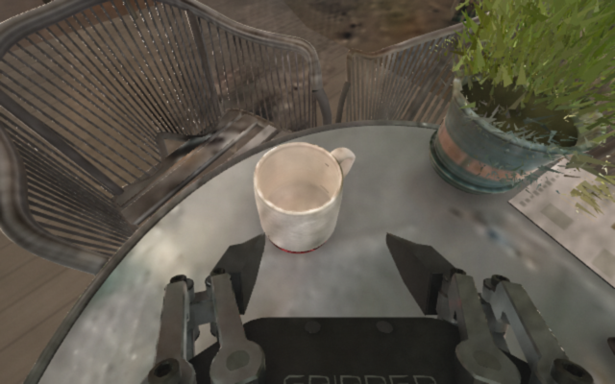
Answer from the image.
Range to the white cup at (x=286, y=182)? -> 31.4 cm.
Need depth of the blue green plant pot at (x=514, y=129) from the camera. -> 27.8 cm.
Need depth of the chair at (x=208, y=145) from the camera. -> 73.2 cm.
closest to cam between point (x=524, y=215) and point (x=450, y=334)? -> Point (x=450, y=334).
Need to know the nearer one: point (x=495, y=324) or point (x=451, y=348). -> Point (x=451, y=348).
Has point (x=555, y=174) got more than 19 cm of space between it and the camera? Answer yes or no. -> Yes.
